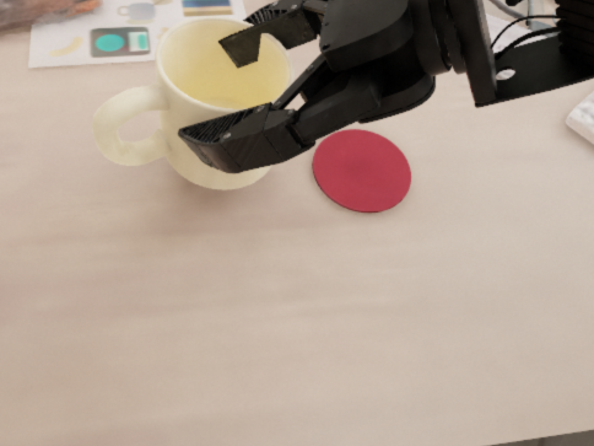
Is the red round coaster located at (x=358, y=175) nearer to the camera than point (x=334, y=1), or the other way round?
point (x=334, y=1)
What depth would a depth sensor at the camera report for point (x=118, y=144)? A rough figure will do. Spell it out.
thirty-one centimetres
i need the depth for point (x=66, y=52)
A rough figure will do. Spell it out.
forty-four centimetres
